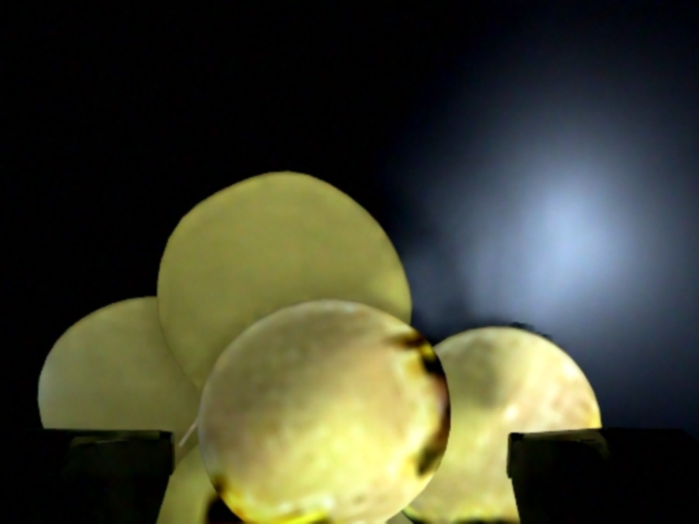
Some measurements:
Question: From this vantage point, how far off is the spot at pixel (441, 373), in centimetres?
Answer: I'd estimate 9.5 cm.

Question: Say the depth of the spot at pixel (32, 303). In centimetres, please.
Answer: Depth: 9.9 cm.

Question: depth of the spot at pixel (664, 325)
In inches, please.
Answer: Depth: 4.1 in.

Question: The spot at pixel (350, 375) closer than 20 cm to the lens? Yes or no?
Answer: yes

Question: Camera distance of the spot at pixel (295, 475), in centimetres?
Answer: I'd estimate 9.4 cm.

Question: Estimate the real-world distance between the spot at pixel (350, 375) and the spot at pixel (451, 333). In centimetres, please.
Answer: About 1.8 cm apart.

